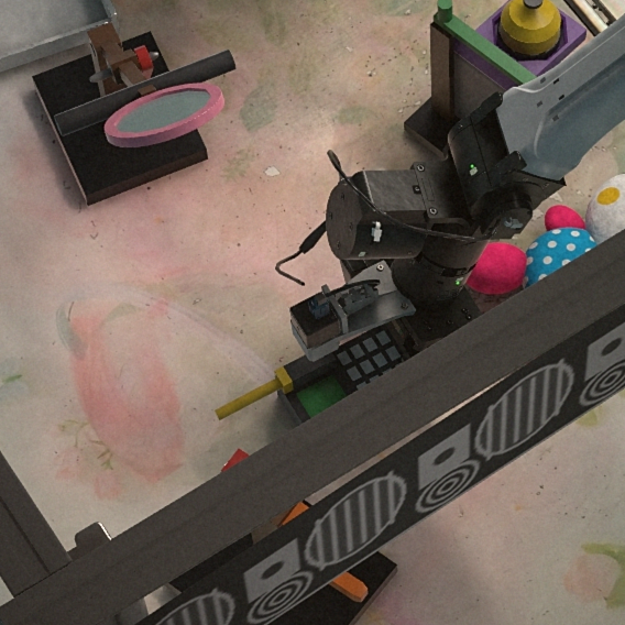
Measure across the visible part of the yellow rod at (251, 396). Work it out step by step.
True size ≈ 5.8 cm
Edges: (216, 415), (280, 382)
Size in the image = √((280 − 216)² + (415 − 382)²) = 72 px
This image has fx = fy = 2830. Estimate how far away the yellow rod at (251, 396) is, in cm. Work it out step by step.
Distance = focal length × true size ÷ size in the image = 2830 × 5.8 ÷ 72 = 228.0 cm
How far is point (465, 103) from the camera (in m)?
2.356
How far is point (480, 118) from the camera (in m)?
2.072
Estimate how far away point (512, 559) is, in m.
2.218
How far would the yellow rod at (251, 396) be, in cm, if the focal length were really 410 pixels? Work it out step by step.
Distance = focal length × true size ÷ size in the image = 410 × 5.8 ÷ 72 = 33.0 cm
